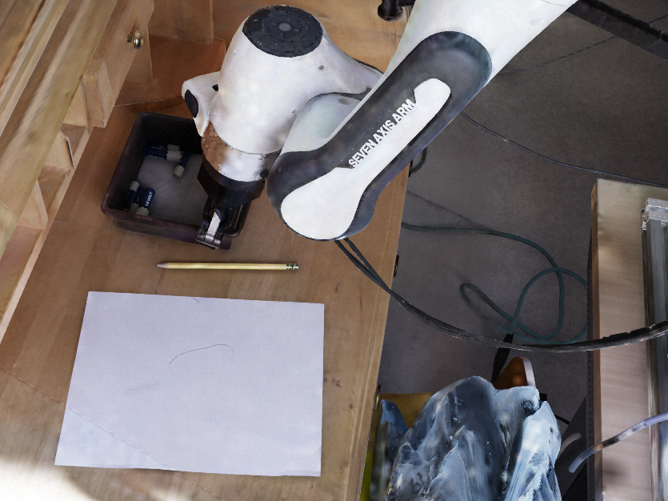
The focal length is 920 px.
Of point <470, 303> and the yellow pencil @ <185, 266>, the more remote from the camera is point <470, 303>.
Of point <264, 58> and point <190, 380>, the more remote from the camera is point <190, 380>.
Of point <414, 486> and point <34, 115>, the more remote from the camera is point <414, 486>.
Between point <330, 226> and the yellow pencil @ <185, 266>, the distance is 34.7cm.
